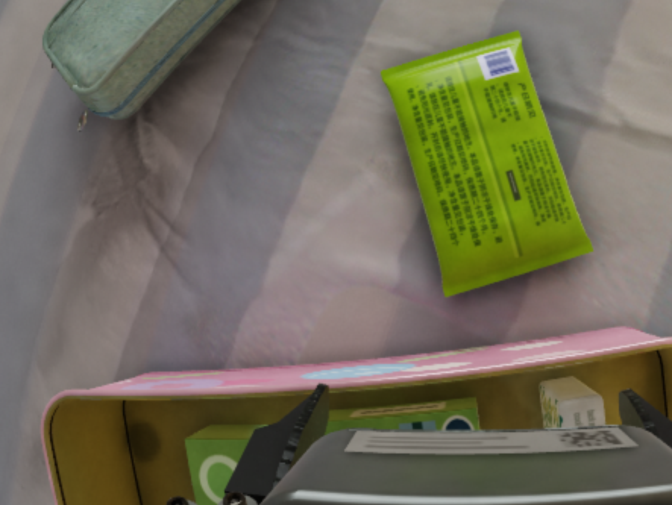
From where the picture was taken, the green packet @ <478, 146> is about 254 mm away.
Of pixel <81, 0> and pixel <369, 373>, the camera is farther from pixel <81, 0>.
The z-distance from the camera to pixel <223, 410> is 293 mm.
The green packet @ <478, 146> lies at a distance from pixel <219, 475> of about 188 mm.
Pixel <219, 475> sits 262 mm from the camera.
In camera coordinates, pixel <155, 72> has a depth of 290 mm.
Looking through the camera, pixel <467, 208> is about 254 mm away.
